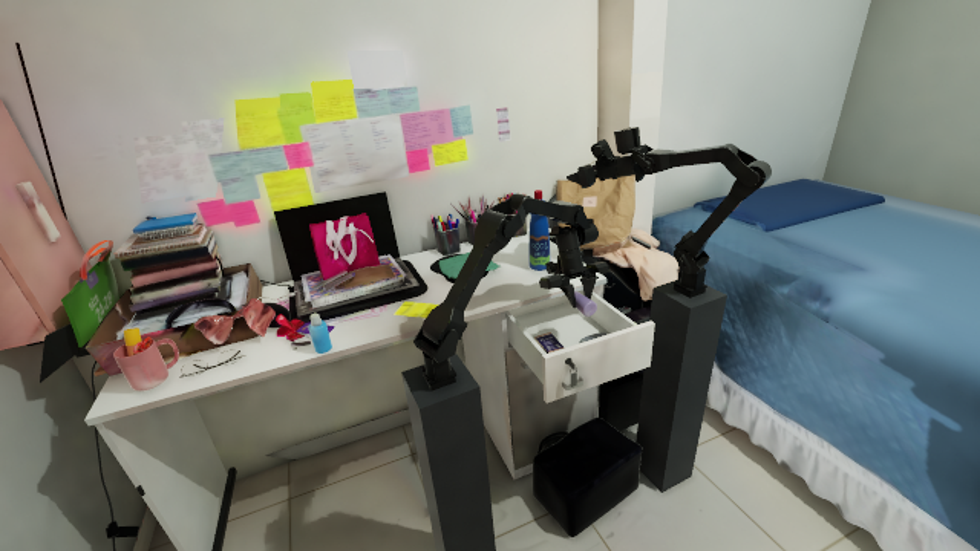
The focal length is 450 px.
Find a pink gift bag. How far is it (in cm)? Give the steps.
Position in the image: (346, 251)
Endpoints: (315, 252), (373, 238)
Size in pixels = sqrt((373 - 315)^2 + (252 - 238)^2) = 60 px
Physical size: about 17.7 cm
Distance = focal length * physical size / size in pixels = 450 * 17.7 / 60 = 132.8 cm
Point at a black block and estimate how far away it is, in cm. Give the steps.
Position in the image: (565, 479)
Endpoints: (539, 503), (626, 436)
Size in pixels = sqrt((626 - 539)^2 + (503 - 436)^2) = 110 px
Physical size: about 37.1 cm
Distance = focal length * physical size / size in pixels = 450 * 37.1 / 110 = 151.8 cm
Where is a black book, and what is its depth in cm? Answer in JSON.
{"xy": [193, 254], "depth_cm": 127.2}
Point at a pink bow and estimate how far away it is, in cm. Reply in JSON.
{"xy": [253, 312], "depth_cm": 116.1}
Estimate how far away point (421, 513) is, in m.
1.560
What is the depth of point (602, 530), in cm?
145.4
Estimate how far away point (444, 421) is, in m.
0.988
